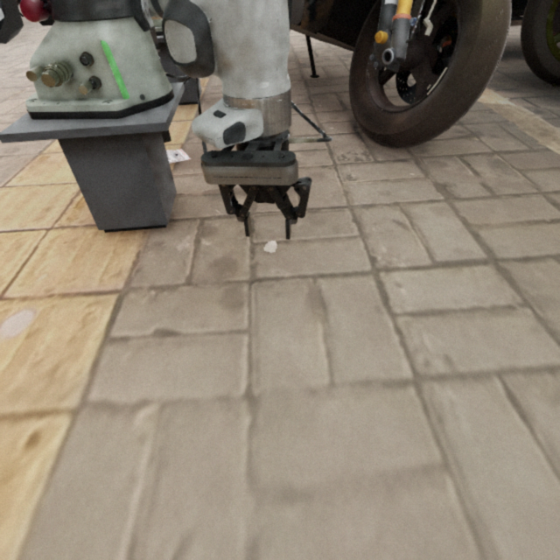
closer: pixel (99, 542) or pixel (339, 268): pixel (99, 542)
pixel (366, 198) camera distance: 75.1 cm
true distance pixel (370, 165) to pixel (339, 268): 39.5 cm
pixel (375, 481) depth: 34.8 cm
